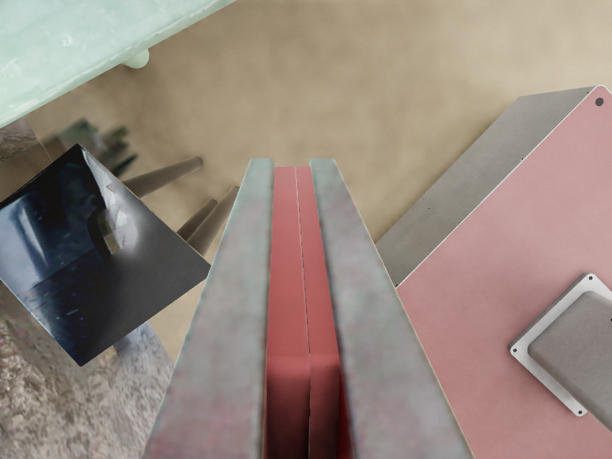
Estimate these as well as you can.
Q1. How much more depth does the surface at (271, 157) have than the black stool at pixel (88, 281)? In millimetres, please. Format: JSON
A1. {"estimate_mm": 642}

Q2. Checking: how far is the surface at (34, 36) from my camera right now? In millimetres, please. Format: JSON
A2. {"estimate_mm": 303}

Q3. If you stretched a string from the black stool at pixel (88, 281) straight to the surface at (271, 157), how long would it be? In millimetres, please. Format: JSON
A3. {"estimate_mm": 677}

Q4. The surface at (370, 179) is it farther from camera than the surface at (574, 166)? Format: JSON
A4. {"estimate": true}

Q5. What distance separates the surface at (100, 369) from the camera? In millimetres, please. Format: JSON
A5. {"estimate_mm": 840}

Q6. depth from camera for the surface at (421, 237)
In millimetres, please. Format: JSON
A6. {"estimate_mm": 869}

